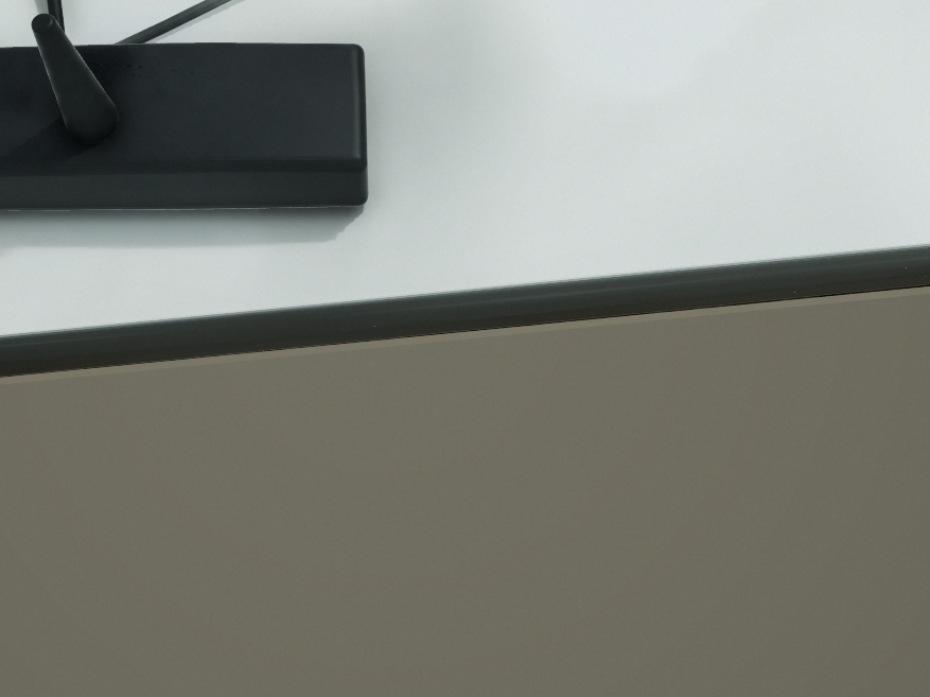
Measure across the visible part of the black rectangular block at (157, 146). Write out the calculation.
Physical size ≈ 6.0 cm
Edges: (157, 43), (158, 209)
Apparent size = √((158 - 157)² + (209 - 43)²) = 166 px
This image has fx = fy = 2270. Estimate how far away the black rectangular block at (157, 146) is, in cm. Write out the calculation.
Distance = focal length · physical size / apparent size = 2270 · 6.0 / 166 = 82.0 cm
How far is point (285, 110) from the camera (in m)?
0.805
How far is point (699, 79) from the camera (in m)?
0.848
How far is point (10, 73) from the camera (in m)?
0.816
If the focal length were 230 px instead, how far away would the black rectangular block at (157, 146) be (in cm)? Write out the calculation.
Distance = focal length · physical size / apparent size = 230 · 6.0 / 166 = 8.3 cm
